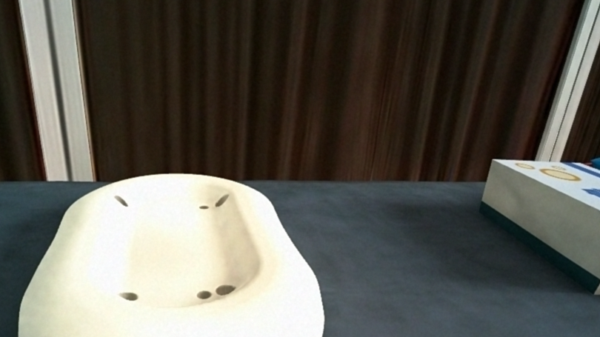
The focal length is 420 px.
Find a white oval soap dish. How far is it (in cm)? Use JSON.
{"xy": [179, 258], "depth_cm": 16.5}
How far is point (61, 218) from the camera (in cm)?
22.9
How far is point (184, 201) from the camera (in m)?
0.222
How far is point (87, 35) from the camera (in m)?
0.410
